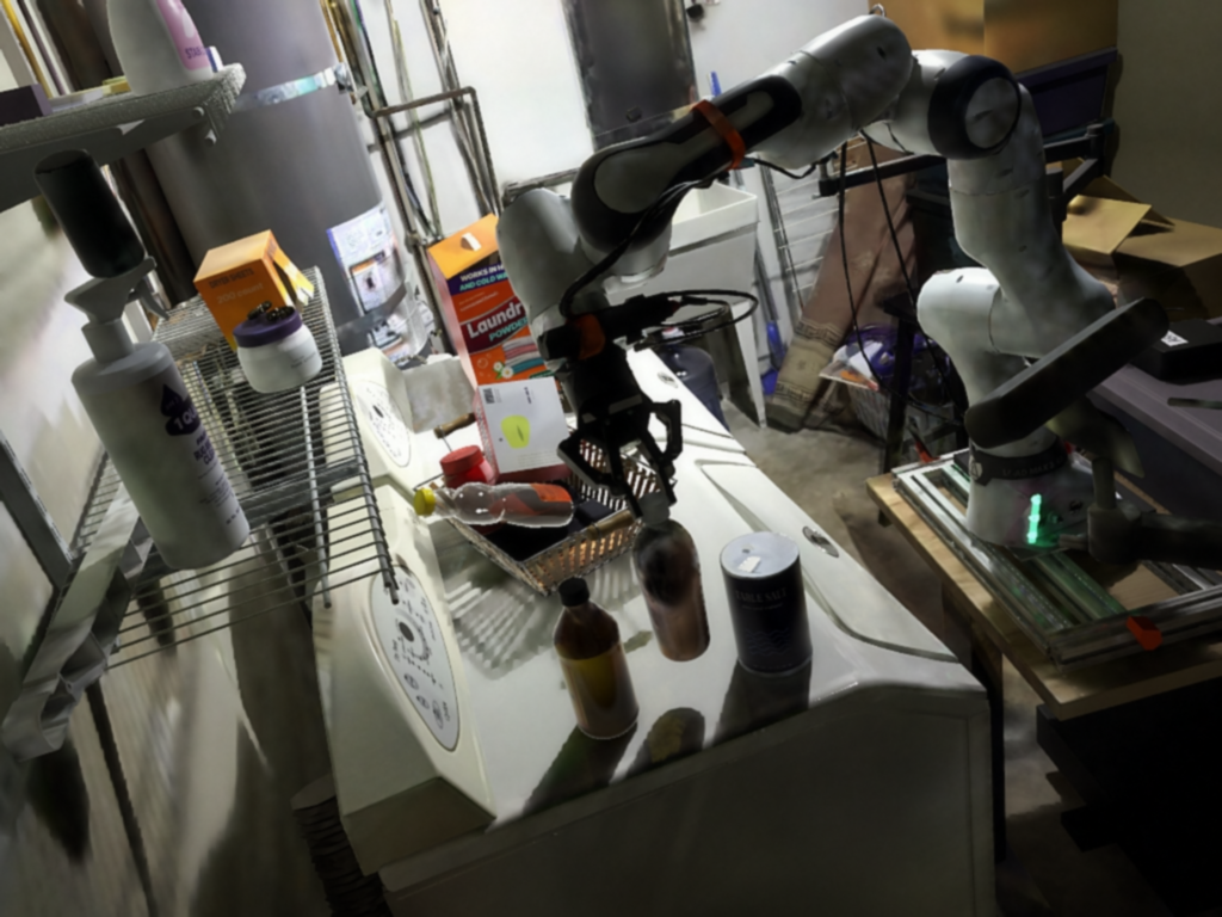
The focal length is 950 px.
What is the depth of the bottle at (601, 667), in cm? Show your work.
Physical size ≈ 6.8 cm
Edges: (564, 679), (626, 660)
Size in the image = √((626 − 564)² + (679 − 660)²) = 65 px
Depth = focal length × physical size / size in the image = 950 × 6.8 / 65 = 99.4 cm
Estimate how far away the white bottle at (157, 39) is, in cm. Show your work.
Physical size ≈ 8.7 cm
Edges: (115, 51), (196, 30)
Size in the image = √((196 − 115)² + (51 − 30)²) = 84 px
Depth = focal length × physical size / size in the image = 950 × 8.7 / 84 = 98.4 cm
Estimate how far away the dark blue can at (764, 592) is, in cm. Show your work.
Physical size ≈ 15.9 cm
Edges: (756, 532), (776, 676)
Size in the image = √((776 − 756)² + (676 − 532)²) = 145 px
Depth = focal length × physical size / size in the image = 950 × 15.9 / 145 = 104.2 cm
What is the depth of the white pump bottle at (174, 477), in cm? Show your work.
Physical size ≈ 23.2 cm
Edges: (99, 324), (217, 562)
Size in the image = √((217 − 99)² + (562 − 324)²) = 266 px
Depth = focal length × physical size / size in the image = 950 × 23.2 / 266 = 82.9 cm
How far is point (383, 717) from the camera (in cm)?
93.7
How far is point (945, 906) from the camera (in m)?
1.192
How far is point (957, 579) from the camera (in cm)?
140.1
